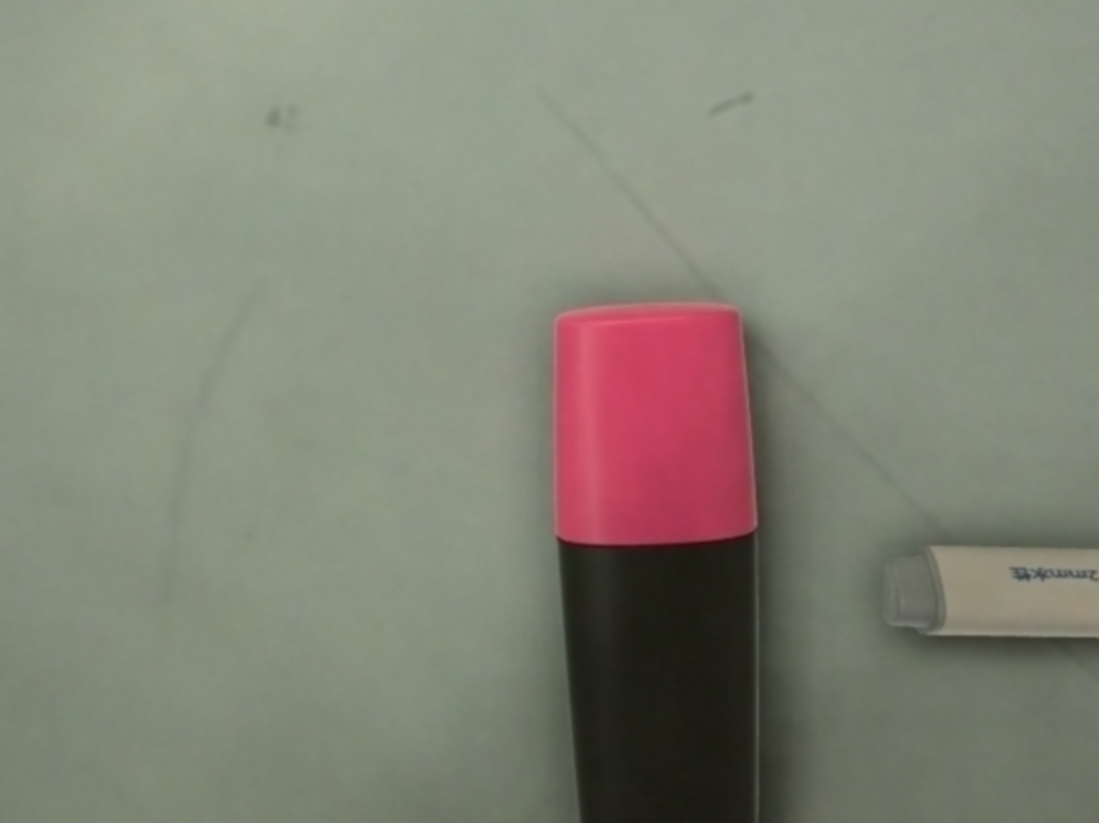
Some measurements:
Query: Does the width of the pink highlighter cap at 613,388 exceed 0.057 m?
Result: no
